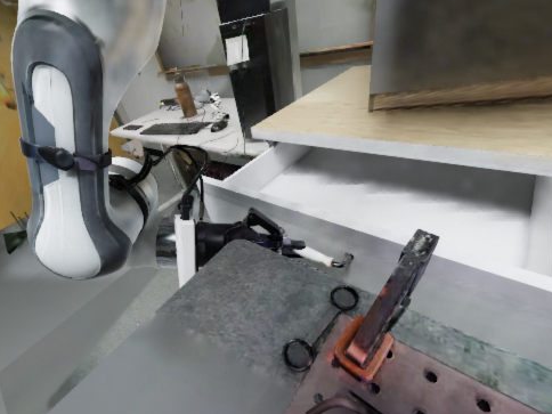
How far off is the water bottle at pixel 187,106 from whoever took this picture in centimetres?
160.1
Camera-wise, the computer at pixel 258,78 or the spot at pixel 90,292, which is closer?
computer at pixel 258,78
If you stretched a string from the water bottle at pixel 187,106 straight to the keyboard at pixel 193,129, how long would it be in centimetres?
33.9
Of the two, the spot at pixel 505,42 and the spot at pixel 92,355, which is closest to the camera?
spot at pixel 505,42
Judge whether the spot at pixel 122,39 lies more than 30cm away from the camera. (yes/no)
no
which one closer to camera, the spot at pixel 256,260 or the keyboard at pixel 193,129?
spot at pixel 256,260
